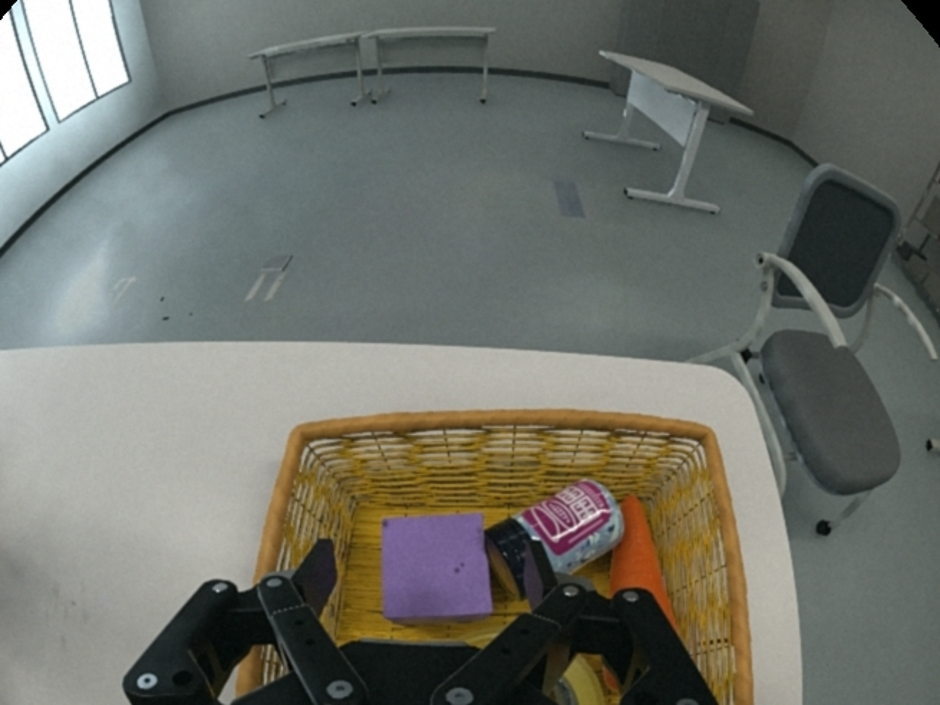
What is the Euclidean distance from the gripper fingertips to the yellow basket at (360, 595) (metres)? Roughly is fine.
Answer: About 0.12 metres
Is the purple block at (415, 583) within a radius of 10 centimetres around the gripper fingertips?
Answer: Yes
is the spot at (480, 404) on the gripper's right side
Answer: Yes
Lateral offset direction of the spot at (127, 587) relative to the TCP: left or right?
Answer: Left
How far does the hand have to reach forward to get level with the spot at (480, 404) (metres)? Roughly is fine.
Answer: About 0.18 metres
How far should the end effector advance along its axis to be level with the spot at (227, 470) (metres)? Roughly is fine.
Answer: About 0.14 metres
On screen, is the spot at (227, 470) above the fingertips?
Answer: Yes
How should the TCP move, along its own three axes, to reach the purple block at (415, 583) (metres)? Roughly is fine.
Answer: Left 0.01 metres, down 0.04 metres, forward 0.03 metres
